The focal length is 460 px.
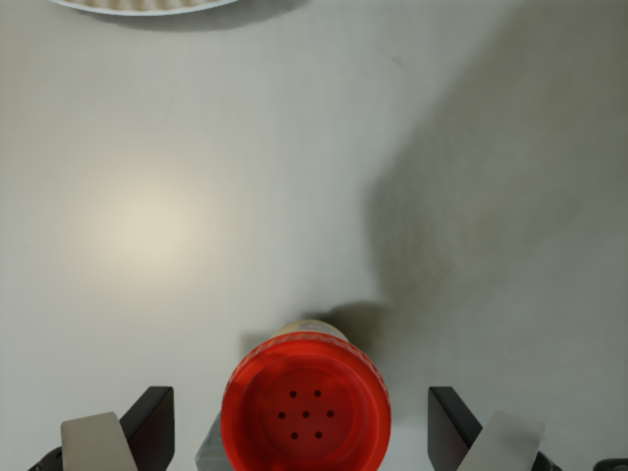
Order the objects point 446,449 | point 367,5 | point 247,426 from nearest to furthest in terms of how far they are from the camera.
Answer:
1. point 446,449
2. point 247,426
3. point 367,5

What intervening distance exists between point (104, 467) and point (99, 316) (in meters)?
0.130

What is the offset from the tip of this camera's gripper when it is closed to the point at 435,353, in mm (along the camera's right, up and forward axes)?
(53, 6, 42)

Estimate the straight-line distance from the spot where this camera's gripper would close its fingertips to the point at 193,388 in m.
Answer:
0.065

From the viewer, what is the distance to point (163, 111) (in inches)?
7.42

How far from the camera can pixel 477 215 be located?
0.613 feet

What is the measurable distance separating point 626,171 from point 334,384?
0.475ft

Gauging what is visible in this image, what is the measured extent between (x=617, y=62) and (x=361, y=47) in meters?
0.102

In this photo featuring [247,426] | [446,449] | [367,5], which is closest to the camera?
[446,449]

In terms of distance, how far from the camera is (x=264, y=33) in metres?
0.186

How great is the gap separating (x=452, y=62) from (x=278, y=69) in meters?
0.070

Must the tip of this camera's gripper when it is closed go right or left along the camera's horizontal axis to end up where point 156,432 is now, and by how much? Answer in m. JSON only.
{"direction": "left", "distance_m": 0.038}

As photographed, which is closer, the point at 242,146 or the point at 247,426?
the point at 247,426

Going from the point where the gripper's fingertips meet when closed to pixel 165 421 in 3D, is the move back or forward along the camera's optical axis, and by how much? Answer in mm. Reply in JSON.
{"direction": "back", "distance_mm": 18}

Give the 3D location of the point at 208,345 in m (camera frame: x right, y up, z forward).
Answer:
(-0.044, -0.046, 0.192)

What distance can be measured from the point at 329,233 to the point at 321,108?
0.050 m

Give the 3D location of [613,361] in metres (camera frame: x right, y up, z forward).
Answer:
(0.122, -0.051, 0.188)

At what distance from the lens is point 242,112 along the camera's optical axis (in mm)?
188

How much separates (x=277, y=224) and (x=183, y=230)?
0.039 metres

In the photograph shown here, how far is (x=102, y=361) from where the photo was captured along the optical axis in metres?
0.193

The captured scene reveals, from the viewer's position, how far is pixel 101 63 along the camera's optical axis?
18.8 centimetres

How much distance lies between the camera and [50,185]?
191 millimetres

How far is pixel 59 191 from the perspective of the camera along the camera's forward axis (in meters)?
0.191

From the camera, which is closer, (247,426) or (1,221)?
(247,426)

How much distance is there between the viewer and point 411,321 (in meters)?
0.189

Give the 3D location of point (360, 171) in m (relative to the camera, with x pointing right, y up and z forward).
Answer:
(0.019, 0.026, 0.187)
